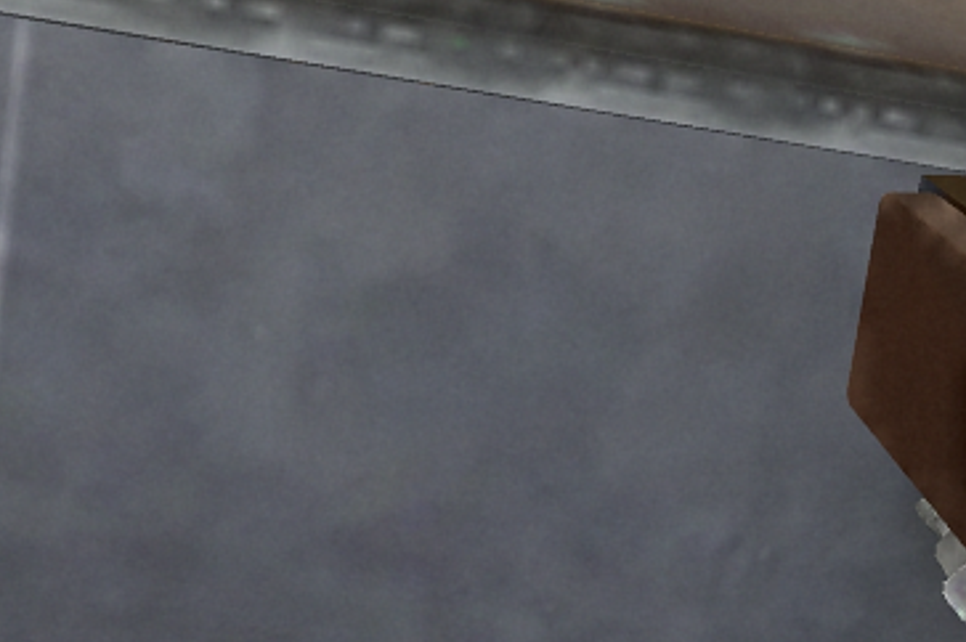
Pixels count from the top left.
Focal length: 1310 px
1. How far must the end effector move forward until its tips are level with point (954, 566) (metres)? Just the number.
0.165
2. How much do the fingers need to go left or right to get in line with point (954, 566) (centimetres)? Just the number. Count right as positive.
14.3
